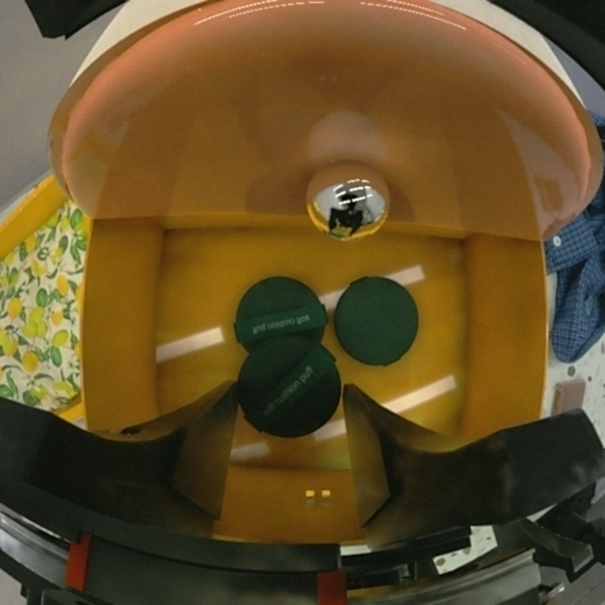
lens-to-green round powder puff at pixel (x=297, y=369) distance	13.8 cm
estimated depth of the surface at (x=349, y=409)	12.4 cm
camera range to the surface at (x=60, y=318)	24.4 cm
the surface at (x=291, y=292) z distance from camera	17.1 cm
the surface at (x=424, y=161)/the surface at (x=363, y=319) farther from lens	the surface at (x=363, y=319)
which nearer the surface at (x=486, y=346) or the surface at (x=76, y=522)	the surface at (x=76, y=522)
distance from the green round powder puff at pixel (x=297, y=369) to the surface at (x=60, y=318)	27.7 cm
